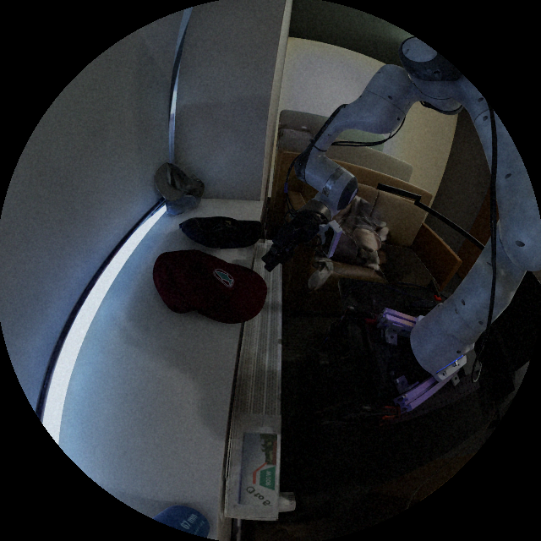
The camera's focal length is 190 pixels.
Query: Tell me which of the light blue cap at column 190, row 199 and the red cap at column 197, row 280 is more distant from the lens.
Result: The light blue cap, I'd say.
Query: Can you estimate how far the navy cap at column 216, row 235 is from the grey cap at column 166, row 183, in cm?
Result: The distance is about 43.9 cm.
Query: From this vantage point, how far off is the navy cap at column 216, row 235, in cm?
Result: Its depth is about 51.9 cm.
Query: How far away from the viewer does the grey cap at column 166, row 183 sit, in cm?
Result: Somewhere near 67.6 cm.
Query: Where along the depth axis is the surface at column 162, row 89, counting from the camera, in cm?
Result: The camera is 42.6 cm from the surface at column 162, row 89.
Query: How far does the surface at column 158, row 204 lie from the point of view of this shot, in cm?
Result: Around 68.4 cm.
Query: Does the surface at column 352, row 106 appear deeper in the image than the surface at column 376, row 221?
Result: no
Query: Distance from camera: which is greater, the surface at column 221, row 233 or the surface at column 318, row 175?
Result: The surface at column 221, row 233, it's more distant.
